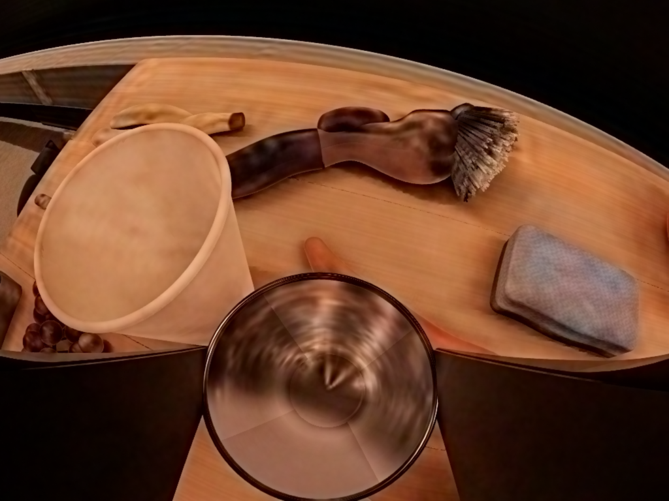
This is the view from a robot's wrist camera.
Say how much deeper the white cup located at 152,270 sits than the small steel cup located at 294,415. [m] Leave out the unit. 0.035
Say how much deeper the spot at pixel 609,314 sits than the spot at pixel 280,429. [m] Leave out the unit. 0.042
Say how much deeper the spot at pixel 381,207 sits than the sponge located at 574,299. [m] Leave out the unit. 0.062
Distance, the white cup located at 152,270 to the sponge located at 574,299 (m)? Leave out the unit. 0.258
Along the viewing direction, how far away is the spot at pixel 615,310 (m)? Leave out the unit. 0.165
